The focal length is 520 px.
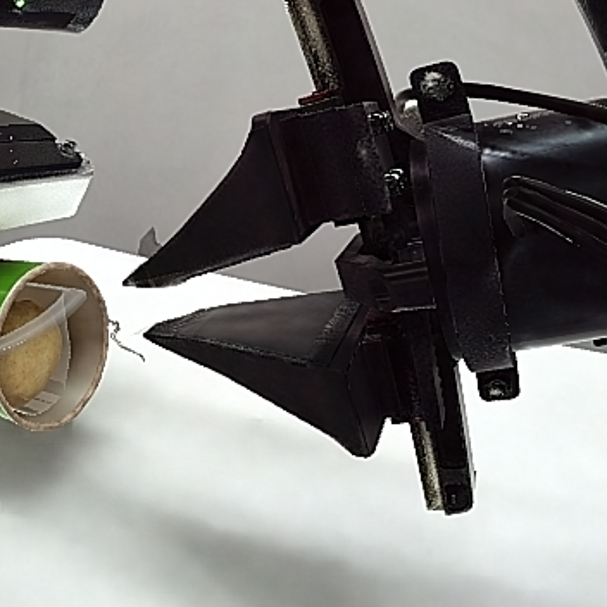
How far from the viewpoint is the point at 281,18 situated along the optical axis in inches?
28.92

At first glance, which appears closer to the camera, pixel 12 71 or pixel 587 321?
pixel 587 321

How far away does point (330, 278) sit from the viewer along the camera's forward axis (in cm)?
84.3

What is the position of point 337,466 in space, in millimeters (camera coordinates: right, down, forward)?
(18, 81, 252)

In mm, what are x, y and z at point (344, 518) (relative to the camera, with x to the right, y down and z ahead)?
(19, 94, 216)

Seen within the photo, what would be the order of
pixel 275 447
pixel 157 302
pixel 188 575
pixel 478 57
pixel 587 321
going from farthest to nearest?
pixel 478 57, pixel 157 302, pixel 275 447, pixel 188 575, pixel 587 321

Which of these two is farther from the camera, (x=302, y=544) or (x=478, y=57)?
(x=478, y=57)

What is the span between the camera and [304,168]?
0.109m

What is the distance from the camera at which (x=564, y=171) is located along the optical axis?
93 mm

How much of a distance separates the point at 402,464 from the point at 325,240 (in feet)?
1.953

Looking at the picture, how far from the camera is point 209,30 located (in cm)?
76.6

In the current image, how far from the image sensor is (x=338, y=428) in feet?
0.408

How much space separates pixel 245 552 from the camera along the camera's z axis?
188 millimetres

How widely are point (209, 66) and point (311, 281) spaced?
1.294 feet

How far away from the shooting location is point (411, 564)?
0.634ft

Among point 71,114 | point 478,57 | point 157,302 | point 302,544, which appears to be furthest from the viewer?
point 71,114

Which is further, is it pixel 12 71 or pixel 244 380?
pixel 12 71

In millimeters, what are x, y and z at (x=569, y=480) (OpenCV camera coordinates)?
(155, 99, 262)

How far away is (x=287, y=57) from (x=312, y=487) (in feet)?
2.295

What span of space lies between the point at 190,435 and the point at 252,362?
5.54 inches

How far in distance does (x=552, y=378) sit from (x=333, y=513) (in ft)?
0.860

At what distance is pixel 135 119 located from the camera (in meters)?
0.844

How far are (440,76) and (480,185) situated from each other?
2.9 centimetres
